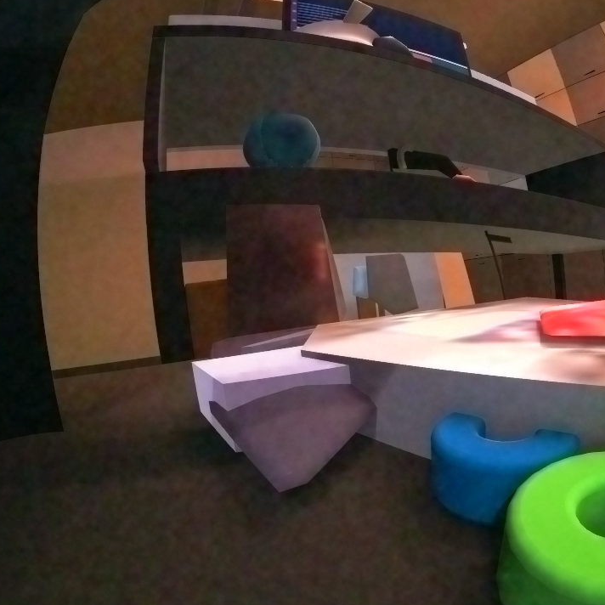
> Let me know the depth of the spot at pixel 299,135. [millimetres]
423 mm
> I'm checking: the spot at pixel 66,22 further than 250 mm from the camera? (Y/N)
N
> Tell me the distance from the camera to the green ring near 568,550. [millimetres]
27 mm
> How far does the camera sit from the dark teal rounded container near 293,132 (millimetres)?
419 mm
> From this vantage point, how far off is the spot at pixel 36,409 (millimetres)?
133 mm
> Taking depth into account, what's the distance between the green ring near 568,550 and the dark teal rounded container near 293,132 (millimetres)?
468 mm
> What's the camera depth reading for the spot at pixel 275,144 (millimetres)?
422 mm
